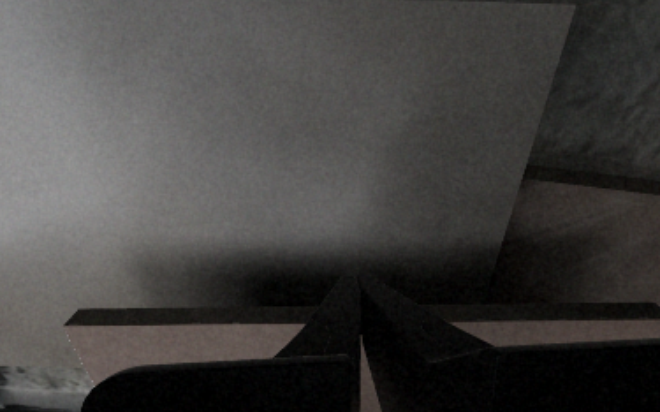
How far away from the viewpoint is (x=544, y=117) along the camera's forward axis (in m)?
0.149

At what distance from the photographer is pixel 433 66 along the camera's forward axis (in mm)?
103

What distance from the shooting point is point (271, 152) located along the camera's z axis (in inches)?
4.56

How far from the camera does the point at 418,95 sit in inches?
4.22

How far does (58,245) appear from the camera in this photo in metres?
0.134

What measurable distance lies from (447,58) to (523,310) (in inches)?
3.31

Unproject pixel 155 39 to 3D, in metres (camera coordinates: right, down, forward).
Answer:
(-0.052, -0.050, 0.100)

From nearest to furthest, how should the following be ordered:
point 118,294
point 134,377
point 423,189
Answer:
point 134,377 → point 423,189 → point 118,294

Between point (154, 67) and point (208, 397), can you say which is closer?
point (208, 397)

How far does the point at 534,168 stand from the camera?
144 millimetres

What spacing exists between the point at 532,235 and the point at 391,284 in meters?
0.063

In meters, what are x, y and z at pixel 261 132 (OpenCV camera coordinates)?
(-0.023, -0.025, 0.113)

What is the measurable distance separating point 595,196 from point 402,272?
8.2 cm

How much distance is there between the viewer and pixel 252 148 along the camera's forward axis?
115 mm

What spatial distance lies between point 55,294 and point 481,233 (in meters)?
0.181

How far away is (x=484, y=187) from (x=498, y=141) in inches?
0.66

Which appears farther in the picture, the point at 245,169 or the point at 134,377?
the point at 245,169

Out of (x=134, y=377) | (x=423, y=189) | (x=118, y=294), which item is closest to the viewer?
(x=134, y=377)

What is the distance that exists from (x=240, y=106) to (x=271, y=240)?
0.052 meters

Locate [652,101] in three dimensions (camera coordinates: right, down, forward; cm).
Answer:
(13.9, -4.5, 14.5)

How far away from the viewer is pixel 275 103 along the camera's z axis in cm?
10.8

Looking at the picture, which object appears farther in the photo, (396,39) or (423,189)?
(423,189)

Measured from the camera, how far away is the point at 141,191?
0.123 meters
